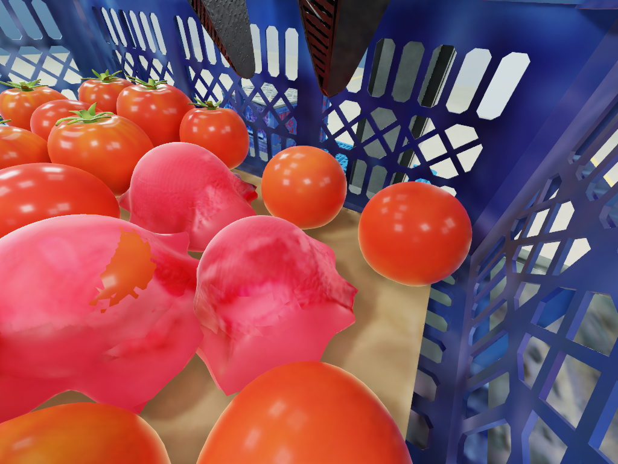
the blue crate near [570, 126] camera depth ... 116 mm
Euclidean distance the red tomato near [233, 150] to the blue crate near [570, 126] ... 220 mm
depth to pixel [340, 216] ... 199 mm
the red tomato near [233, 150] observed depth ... 211 mm
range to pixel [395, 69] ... 149 mm
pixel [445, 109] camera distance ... 147 mm
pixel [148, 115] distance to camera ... 208 mm
